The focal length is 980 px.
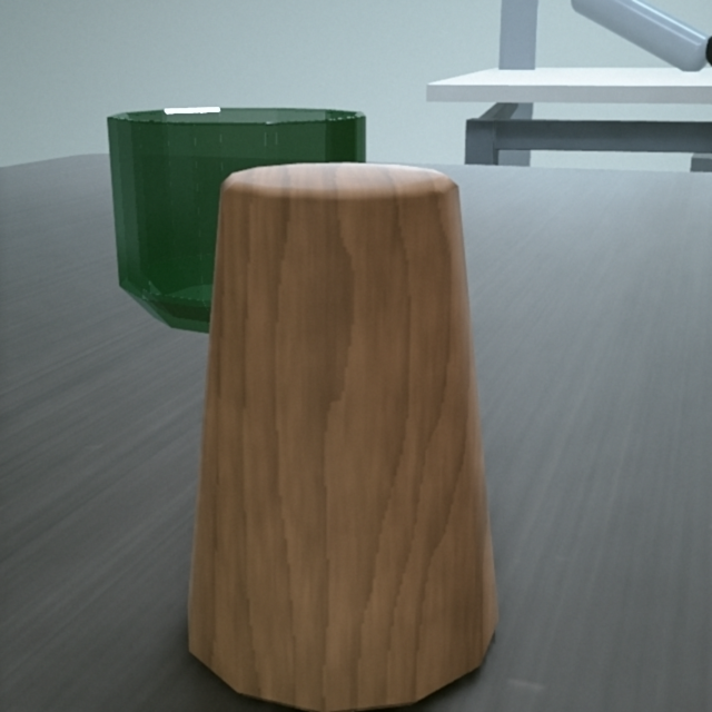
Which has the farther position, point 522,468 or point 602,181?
point 602,181

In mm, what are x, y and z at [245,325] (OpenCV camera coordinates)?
(-10, -3, 87)

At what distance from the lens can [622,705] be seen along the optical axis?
93 millimetres

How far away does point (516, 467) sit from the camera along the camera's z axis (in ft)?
0.481

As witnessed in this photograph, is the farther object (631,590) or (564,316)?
(564,316)

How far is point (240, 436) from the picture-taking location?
0.291ft

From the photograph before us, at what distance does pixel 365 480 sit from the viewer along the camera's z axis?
0.087 meters

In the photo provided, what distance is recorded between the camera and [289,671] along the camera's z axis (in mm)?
90

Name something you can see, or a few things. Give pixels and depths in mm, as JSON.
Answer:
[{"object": "wooden plug", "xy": [317, 276], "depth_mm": 83}]

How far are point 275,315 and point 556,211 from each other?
1.037 feet

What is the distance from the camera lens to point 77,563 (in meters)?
0.119

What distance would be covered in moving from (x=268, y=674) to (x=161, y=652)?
0.016 meters

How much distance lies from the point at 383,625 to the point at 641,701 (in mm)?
27

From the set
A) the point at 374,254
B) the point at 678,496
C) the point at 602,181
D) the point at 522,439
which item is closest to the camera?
the point at 374,254

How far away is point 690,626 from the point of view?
106 millimetres

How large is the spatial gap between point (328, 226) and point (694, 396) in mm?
116

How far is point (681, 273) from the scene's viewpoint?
0.277m

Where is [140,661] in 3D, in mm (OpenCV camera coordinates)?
(-22, 31, 100)
